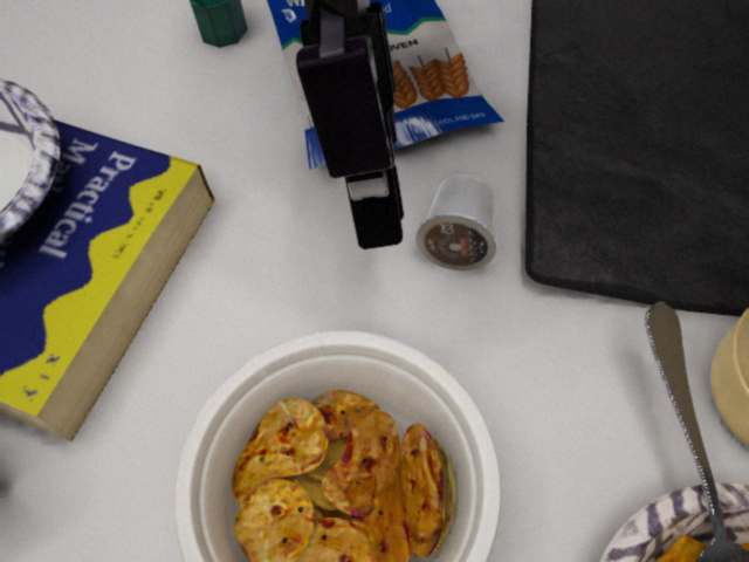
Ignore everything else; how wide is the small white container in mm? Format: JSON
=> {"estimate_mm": 44}
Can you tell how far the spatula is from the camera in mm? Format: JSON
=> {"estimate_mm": 380}
